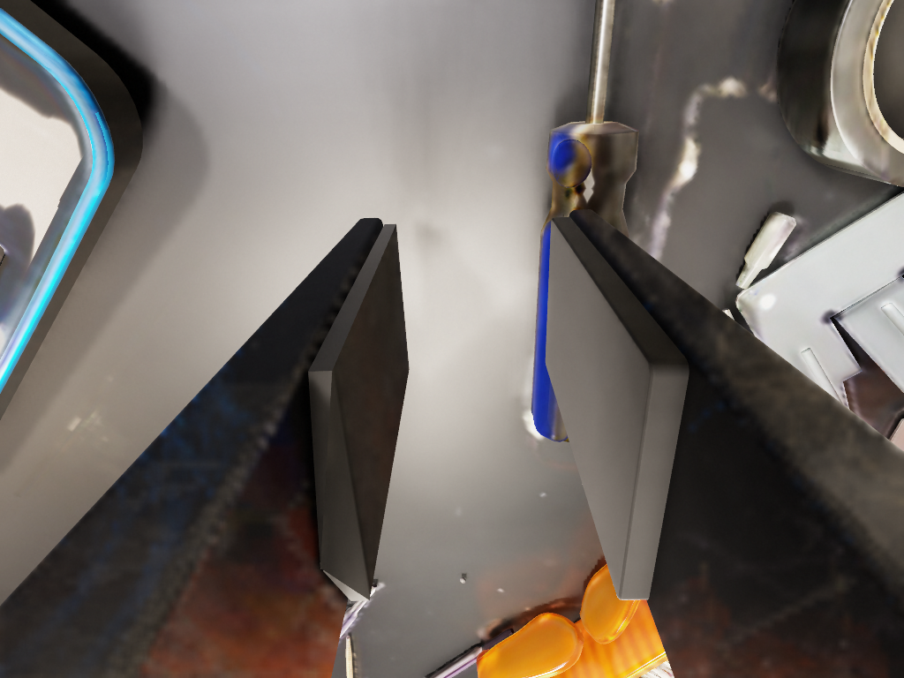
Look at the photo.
In the wrist cam view, is the small whitish stepped rod up or down from where the gripper points, and by how much? (in centimetres) Tell me briefly.
0.5 cm up in the tool frame.
Up or down, and how much, to bring the fingers in line with the surface at (x=614, y=657) in the wrist camera picture? (in centimetres) Tell me briefly.
A correction of 12.6 cm down.
Calculate the end-effector-frame translation, excluding approach, that aligns the gripper with the surface at (x=7, y=418). (in centimetres) Answer in a sentence.
Shift 13.1 cm to the left and 5.1 cm down.
Is the small whitish stepped rod leftwards compared to the claw?
No.
how to center the jaws on the surface at (x=902, y=66)? left or right, up or down, how much
(in centimetres) Answer in a sentence.
Adjust 8.6 cm to the right and 3.8 cm up.
What distance along the pointing axis separates the jaws from the small whitish stepped rod? (in centimetres) Tell me briefly.
About 2.6 cm.
If the end effector travels 8 cm straight along where it's pointed, does it stop short of the surface at (x=7, y=418)?
No.
If I'm looking through this camera, how far away is the surface at (x=614, y=657)? (in centimetres) Answer in a sentence.
I'd say 16.4 cm.
